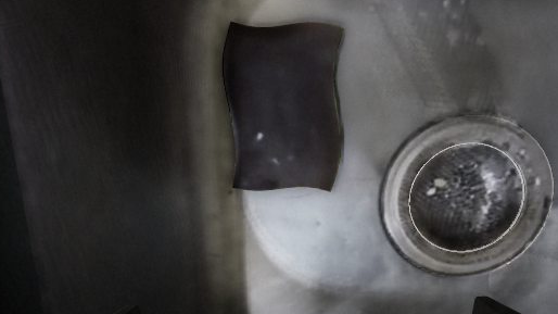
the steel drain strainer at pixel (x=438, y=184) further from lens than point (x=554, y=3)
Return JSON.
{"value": true}
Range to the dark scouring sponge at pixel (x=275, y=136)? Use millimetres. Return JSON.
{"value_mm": 294}
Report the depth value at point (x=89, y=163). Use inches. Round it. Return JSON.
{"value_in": 7}
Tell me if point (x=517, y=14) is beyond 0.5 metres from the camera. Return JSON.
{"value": false}
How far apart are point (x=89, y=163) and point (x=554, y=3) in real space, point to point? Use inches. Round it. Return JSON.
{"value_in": 11}
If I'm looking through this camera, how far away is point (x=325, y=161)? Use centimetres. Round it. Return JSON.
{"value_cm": 29}
